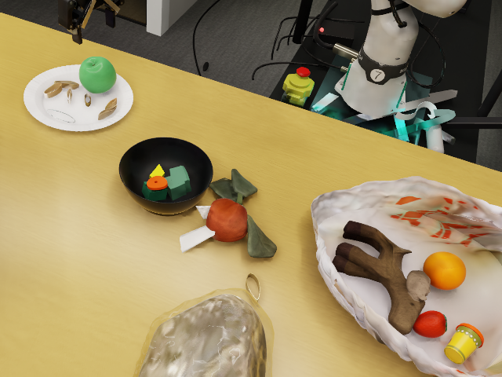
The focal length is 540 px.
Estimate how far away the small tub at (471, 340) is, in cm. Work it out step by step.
True size ≈ 6.1 cm
Opposite edges: (447, 358), (474, 331)
Size in the image = √((474 − 447)² + (358 − 331)²) = 38 px
Distance from the camera = focal length × true size ÷ size in the image = 540 × 6.1 ÷ 38 = 86.7 cm
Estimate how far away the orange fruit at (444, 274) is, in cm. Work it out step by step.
True size ≈ 6.7 cm
Opposite edges: (444, 251), (444, 289)
Size in the image = 289 − 251 = 38 px
Distance from the camera = focal length × true size ÷ size in the image = 540 × 6.7 ÷ 38 = 95.2 cm
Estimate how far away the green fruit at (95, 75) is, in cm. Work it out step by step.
True size ≈ 8.0 cm
Opposite edges: (78, 75), (116, 75)
Size in the image = 116 − 78 = 38 px
Distance from the camera = focal length × true size ÷ size in the image = 540 × 8.0 ÷ 38 = 113.7 cm
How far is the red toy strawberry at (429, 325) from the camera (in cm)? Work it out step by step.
True size ≈ 4.5 cm
Opposite edges: (429, 310), (429, 338)
Size in the image = 338 − 310 = 28 px
Distance from the camera = focal length × true size ÷ size in the image = 540 × 4.5 ÷ 28 = 86.8 cm
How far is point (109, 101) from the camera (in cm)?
116.3
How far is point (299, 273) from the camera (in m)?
0.950
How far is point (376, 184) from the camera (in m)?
1.068
